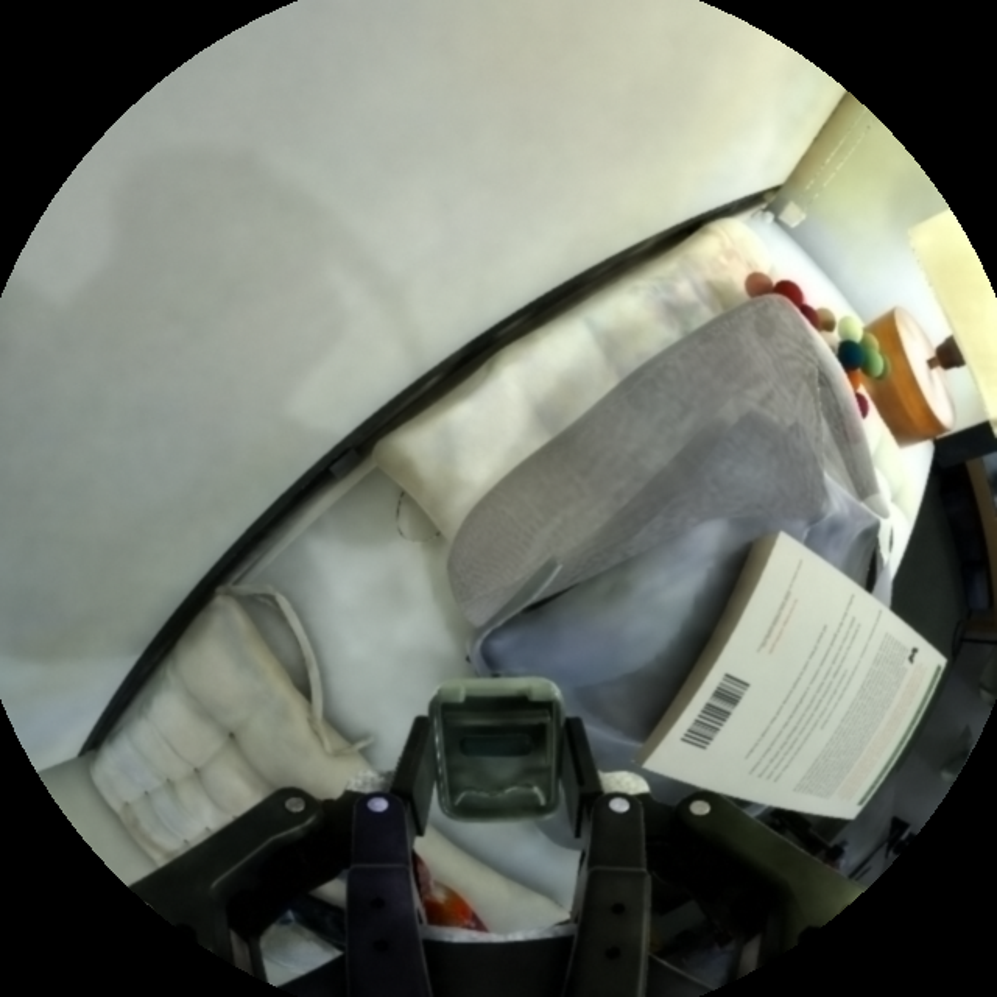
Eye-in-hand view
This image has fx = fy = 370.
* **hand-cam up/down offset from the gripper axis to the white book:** 0.018 metres down
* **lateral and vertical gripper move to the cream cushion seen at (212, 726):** 0.219 metres to the left, 0.097 metres down
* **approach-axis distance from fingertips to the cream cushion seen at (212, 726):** 0.075 metres
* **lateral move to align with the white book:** 0.191 metres to the right
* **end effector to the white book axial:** 0.016 metres
